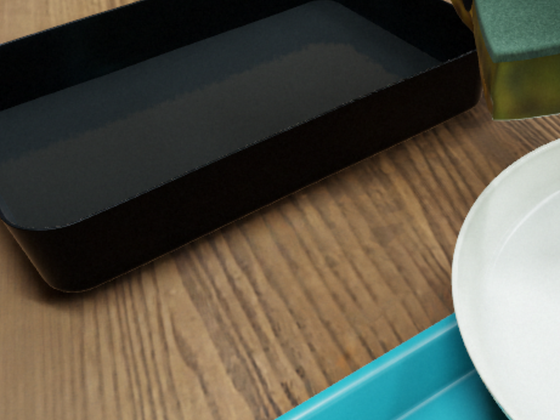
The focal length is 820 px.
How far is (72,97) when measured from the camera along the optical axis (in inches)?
19.74

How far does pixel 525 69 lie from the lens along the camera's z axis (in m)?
0.255

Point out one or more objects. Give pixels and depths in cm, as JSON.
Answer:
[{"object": "black tray", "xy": [312, 45], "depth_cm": 51.9}]

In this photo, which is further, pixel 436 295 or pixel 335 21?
pixel 335 21

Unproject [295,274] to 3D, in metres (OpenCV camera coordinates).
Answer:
(0.008, 0.028, 0.371)

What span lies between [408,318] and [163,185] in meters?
0.118

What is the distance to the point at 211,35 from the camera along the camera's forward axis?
542 mm

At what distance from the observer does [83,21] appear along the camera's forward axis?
1.636ft

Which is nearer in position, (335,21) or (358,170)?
(358,170)

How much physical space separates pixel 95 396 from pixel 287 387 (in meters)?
0.074

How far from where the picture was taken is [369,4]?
0.530m

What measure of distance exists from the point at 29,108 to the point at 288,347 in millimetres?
246

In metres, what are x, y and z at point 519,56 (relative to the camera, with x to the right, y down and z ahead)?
(0.076, -0.048, 0.252)

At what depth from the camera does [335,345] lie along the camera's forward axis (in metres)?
0.337

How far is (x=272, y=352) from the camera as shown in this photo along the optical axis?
0.338 meters

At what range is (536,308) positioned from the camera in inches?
11.98

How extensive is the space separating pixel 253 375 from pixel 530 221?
128 mm
